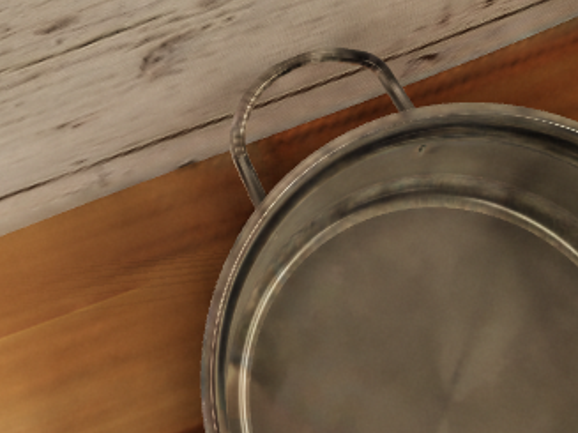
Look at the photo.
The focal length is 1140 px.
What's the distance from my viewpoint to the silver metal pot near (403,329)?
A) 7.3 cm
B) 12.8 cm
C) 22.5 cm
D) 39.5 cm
C
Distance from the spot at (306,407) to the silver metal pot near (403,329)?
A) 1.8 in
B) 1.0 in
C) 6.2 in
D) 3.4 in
B
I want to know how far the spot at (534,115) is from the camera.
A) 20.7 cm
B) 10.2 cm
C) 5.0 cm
A
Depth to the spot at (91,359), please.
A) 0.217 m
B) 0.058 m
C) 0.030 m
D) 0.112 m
A
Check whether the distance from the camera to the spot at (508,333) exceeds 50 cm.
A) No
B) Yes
A
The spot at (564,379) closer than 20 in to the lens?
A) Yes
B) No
A
